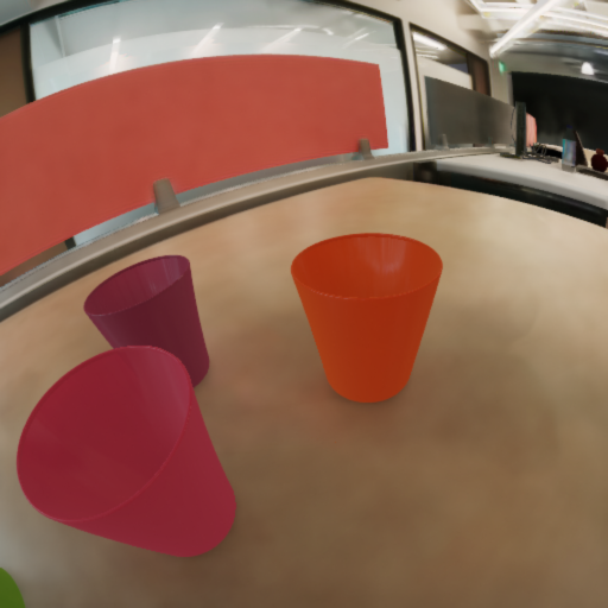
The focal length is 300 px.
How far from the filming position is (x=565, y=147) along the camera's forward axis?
2.577 ft

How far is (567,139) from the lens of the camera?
0.761 metres

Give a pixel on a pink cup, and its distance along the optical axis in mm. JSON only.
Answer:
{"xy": [124, 469], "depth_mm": 119}
